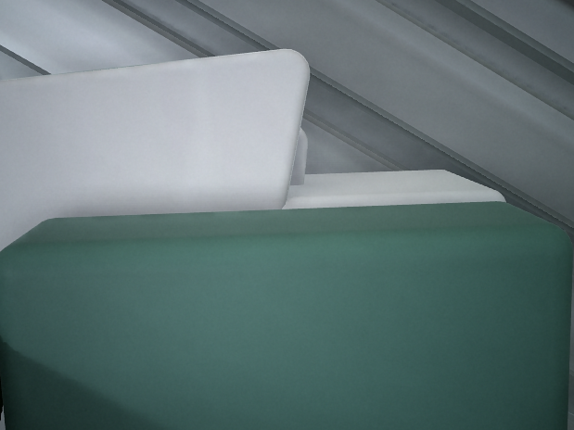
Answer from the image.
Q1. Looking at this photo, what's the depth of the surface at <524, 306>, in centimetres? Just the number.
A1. 10.8

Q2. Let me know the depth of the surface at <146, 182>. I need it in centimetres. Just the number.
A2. 13.2

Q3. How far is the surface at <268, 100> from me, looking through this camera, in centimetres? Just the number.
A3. 13.1

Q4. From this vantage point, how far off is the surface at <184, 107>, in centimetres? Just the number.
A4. 13.1

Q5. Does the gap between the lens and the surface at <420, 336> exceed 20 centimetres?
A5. nope

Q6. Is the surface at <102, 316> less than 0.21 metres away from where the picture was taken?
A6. yep

